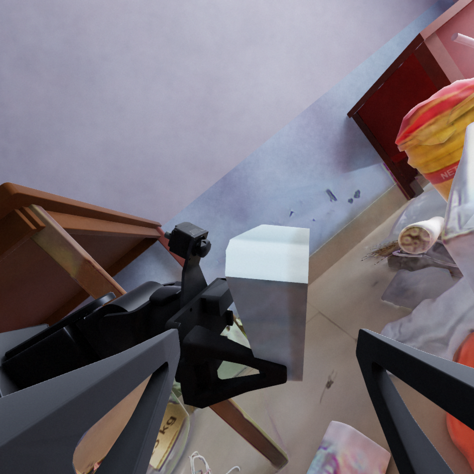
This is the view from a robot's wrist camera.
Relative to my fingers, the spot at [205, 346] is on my left.
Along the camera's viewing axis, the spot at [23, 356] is 29.1 centimetres out.
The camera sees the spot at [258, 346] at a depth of 17.6 centimetres.
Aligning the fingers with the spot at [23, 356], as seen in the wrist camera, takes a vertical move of 13.2 centimetres down.
